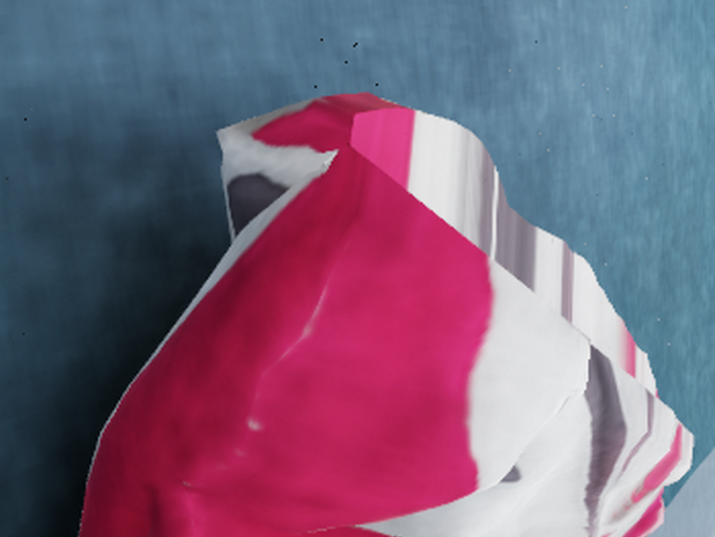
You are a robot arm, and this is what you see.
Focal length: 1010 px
closer one? the surface at (534, 125) / the surface at (409, 101)
1) the surface at (409, 101) 2) the surface at (534, 125)
1

Depth-wise, the surface at (654, 521) or the surface at (472, 105): which comes first?
1) the surface at (472, 105) 2) the surface at (654, 521)
2

How far away from the viewer does the surface at (141, 82) sit?
1) 5.9 centimetres 2) 10.7 centimetres 3) 19.6 centimetres 4) 3.2 centimetres
3

